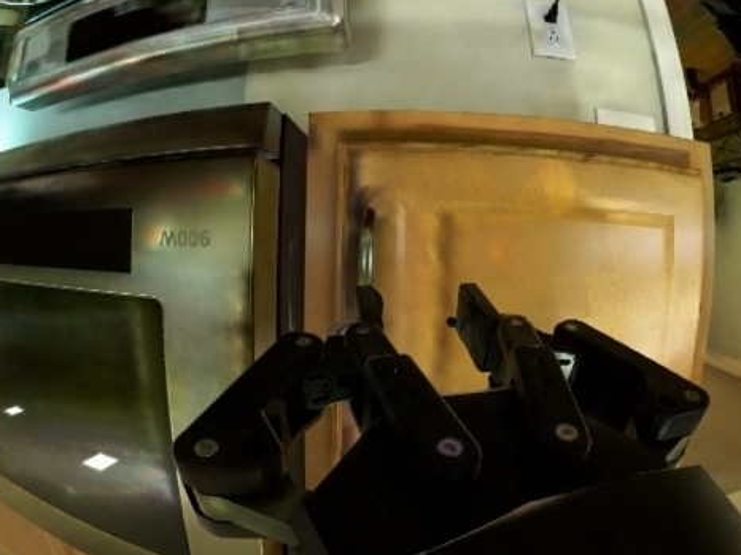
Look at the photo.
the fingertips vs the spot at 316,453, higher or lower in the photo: higher
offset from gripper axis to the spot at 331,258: 3.8 cm left, 2.9 cm down
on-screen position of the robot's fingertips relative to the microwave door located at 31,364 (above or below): above
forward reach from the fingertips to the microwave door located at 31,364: 8.5 cm
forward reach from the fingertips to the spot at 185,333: 6.1 cm
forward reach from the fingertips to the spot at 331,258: 15.1 cm
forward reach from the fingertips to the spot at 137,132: 12.5 cm
